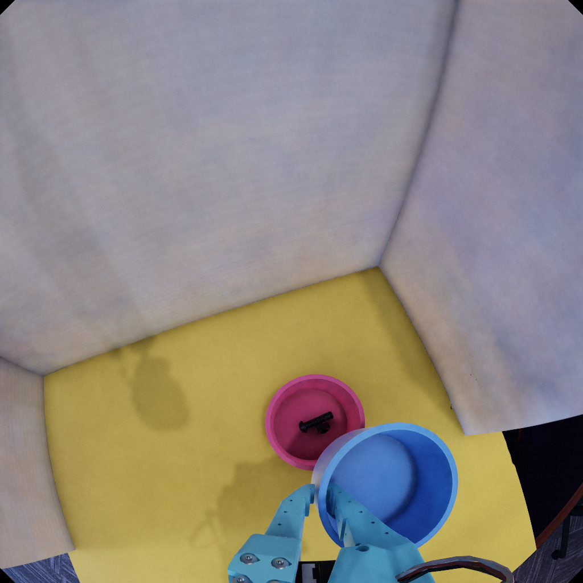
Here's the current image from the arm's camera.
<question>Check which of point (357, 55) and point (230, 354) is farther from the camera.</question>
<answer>point (230, 354)</answer>
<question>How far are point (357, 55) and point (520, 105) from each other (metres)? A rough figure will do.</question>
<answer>0.10 m</answer>
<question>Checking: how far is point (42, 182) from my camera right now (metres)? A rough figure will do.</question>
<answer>0.11 m</answer>
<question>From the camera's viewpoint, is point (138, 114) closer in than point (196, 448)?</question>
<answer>yes</answer>
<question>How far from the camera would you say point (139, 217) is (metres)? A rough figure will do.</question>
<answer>0.17 m</answer>
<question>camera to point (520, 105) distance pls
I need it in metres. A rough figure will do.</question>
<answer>0.09 m</answer>
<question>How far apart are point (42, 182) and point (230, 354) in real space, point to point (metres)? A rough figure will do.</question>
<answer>0.24 m</answer>
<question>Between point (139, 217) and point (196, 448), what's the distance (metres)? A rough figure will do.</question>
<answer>0.22 m</answer>
